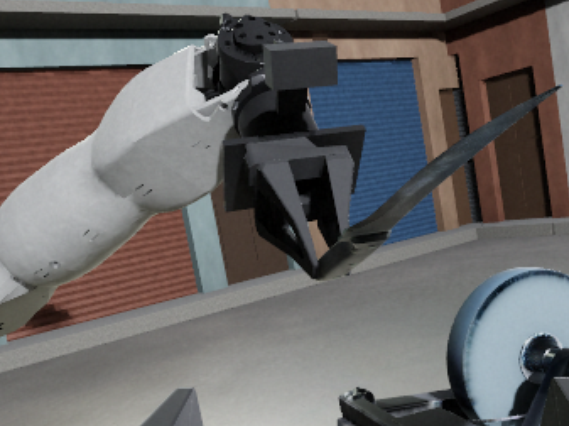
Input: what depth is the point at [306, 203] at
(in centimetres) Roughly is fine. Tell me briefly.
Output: That's 50 cm.
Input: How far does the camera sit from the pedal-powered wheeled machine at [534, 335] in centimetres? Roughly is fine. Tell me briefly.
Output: Estimated at 42 cm.
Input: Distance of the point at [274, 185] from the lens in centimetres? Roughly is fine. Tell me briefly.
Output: I'd say 45 cm.
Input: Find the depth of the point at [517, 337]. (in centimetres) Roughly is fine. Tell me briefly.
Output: That's 42 cm.
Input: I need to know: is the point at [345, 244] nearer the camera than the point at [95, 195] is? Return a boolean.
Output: true
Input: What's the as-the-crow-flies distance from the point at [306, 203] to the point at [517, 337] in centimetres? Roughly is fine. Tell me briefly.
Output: roughly 18 cm
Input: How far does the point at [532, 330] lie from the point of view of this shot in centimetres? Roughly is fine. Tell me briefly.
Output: 42 cm.
